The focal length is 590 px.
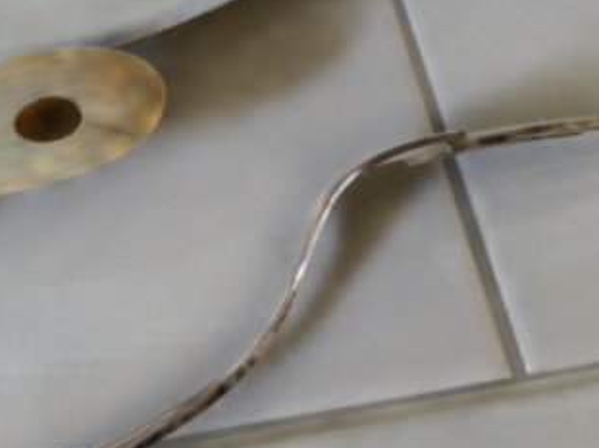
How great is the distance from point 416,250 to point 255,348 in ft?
0.111

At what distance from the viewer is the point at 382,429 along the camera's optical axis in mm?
102

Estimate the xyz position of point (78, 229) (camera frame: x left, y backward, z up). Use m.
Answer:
(0.047, -0.125, -0.001)

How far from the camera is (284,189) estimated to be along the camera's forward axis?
0.118 m

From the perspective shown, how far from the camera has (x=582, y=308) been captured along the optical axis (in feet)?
0.330

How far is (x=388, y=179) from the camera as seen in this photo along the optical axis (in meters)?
0.114

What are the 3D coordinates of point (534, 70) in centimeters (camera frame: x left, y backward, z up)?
(-4.5, -11.4, 3.0)

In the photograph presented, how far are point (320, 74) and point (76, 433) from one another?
0.085m

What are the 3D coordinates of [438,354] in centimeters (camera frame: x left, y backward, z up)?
(-2.3, -10.3, -2.1)

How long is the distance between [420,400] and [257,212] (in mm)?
45

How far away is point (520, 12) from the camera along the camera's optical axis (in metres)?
0.119

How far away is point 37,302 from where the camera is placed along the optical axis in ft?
0.400

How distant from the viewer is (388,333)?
106 mm

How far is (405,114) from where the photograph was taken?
0.117 metres

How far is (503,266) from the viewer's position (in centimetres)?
10.5
